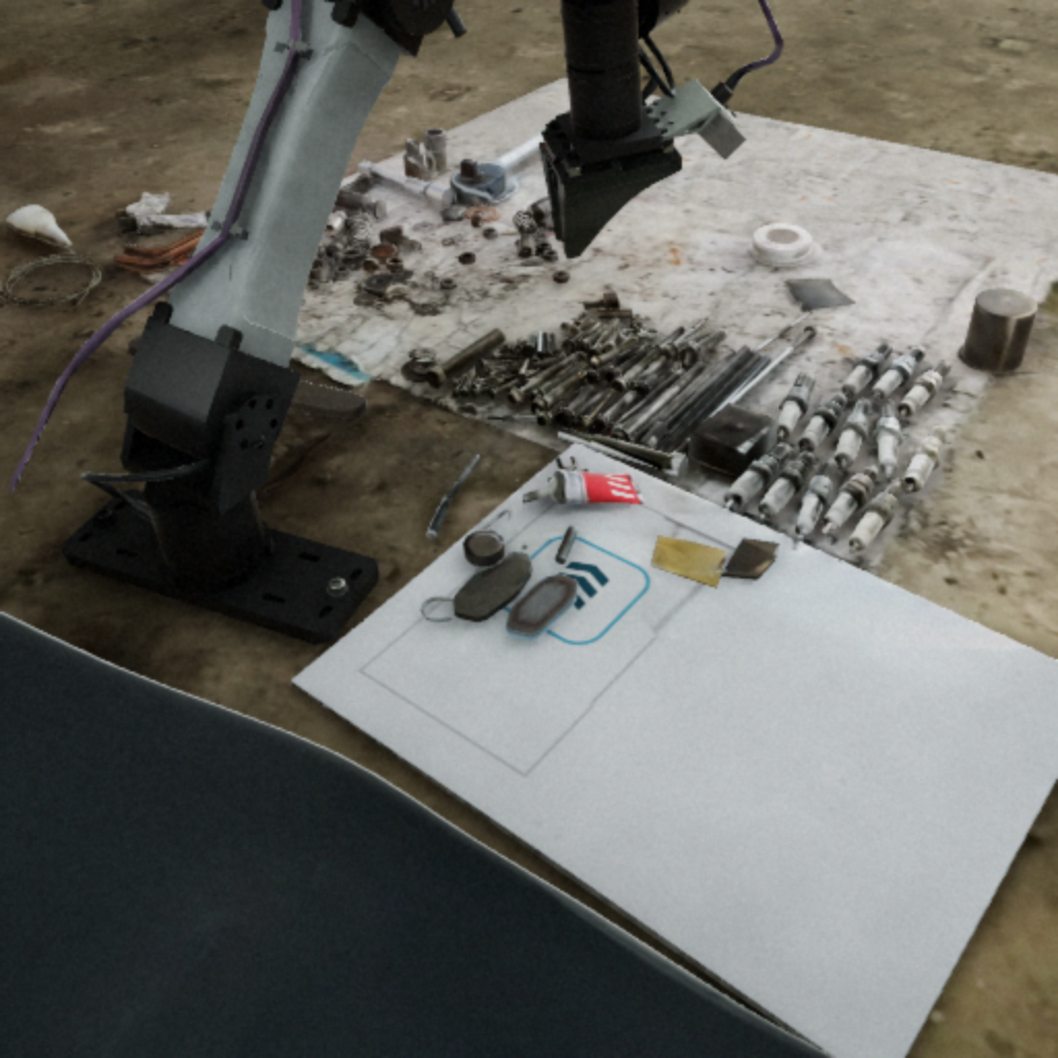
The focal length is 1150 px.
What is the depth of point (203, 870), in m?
0.430
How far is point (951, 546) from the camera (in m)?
0.728
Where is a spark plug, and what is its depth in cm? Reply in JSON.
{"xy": [831, 416], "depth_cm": 80.7}
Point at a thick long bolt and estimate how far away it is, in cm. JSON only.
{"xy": [451, 368], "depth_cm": 87.8}
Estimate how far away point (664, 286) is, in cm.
98.9
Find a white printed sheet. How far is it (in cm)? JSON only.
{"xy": [697, 798], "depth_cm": 57.8}
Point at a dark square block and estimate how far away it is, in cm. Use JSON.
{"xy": [726, 434], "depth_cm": 78.4}
